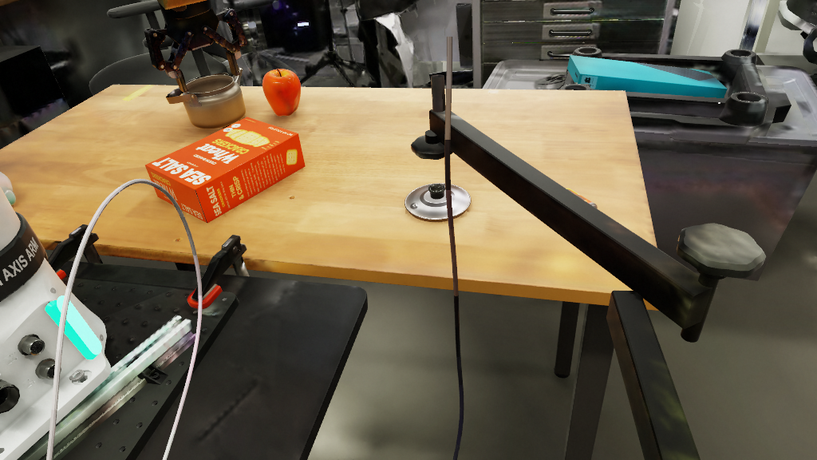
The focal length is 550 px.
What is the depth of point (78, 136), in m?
1.097
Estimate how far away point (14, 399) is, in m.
0.440
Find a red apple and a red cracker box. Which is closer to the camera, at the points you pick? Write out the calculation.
Red apple: pixel (282, 89), depth ≈ 104.5 cm
Red cracker box: pixel (206, 190), depth ≈ 78.1 cm
Compare the depths: 78.1 < 104.5
Answer: red cracker box
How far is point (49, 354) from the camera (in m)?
0.476
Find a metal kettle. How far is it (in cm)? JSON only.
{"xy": [222, 92], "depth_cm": 105.0}
